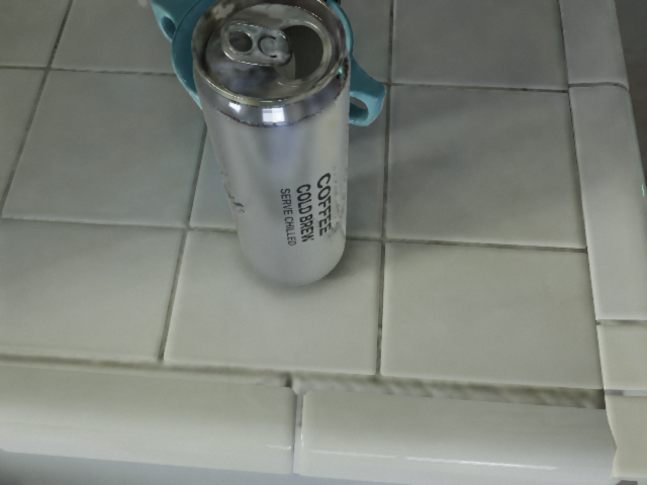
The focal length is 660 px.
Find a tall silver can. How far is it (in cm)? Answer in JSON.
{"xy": [299, 147], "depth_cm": 23.8}
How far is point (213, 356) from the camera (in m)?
0.338
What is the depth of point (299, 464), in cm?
33.5
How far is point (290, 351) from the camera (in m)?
0.339
